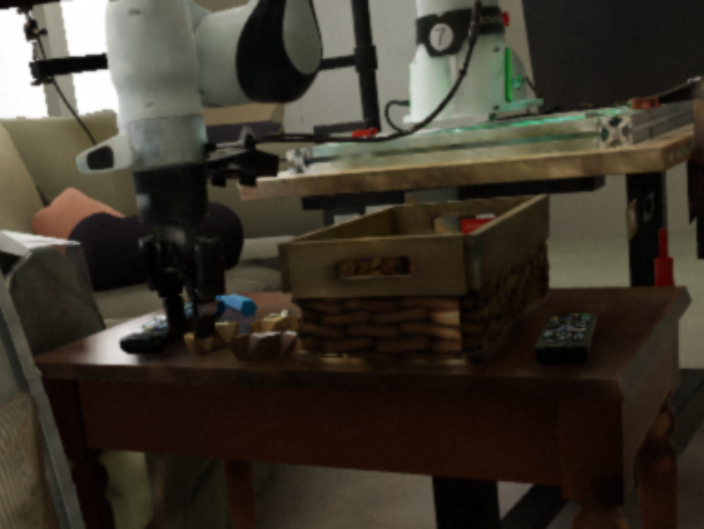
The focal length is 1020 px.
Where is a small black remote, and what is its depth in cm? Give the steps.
Pixel: (575, 329)
Opposite edges: (538, 339), (592, 339)
Apparent size = 592 - 538 = 54 px
Real size ≈ 4.6 cm
Distance = focal length · real size / apparent size = 1020 · 4.6 / 54 = 86.9 cm
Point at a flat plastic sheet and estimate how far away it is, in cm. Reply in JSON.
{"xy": [59, 263], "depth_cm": 128.8}
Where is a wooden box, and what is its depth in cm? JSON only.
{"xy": [424, 283], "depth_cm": 92.2}
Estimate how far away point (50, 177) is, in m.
2.804
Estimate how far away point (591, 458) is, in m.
0.881
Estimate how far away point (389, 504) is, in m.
2.118
